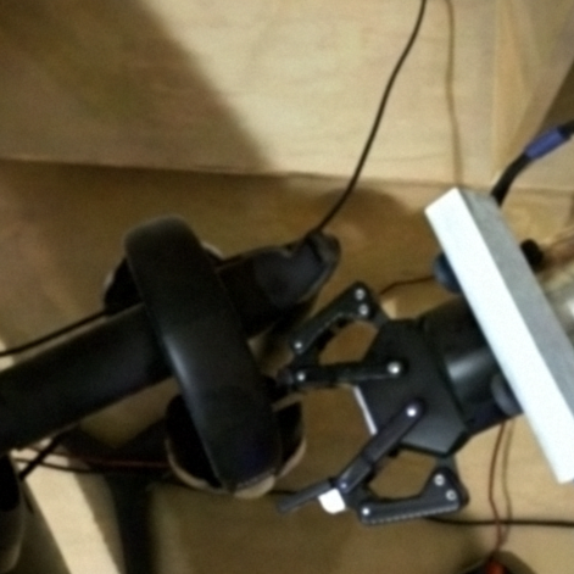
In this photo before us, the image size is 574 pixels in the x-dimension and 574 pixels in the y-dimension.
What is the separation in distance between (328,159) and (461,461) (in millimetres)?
329

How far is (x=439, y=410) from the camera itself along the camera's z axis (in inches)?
15.58

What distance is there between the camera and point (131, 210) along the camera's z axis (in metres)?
0.773

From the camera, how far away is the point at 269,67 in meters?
0.791

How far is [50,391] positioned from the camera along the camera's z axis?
0.377 m

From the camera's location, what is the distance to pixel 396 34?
31.10 inches

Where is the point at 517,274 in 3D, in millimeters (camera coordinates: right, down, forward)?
(103, -5, 322)

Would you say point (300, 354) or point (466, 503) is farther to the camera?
point (300, 354)

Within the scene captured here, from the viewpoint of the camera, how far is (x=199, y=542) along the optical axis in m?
0.679

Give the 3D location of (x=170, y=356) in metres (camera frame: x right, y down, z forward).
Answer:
(-0.063, 0.038, 0.397)

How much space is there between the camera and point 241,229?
75.8 cm

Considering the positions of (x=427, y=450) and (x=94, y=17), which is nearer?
(x=427, y=450)

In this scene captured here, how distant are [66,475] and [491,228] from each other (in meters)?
0.527

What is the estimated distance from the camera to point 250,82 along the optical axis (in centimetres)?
78.8

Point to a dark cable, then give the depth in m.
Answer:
(406, 53), 0.648 m

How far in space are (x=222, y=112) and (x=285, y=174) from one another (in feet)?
0.313

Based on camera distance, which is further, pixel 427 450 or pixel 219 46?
pixel 219 46

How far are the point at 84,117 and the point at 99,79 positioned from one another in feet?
0.151
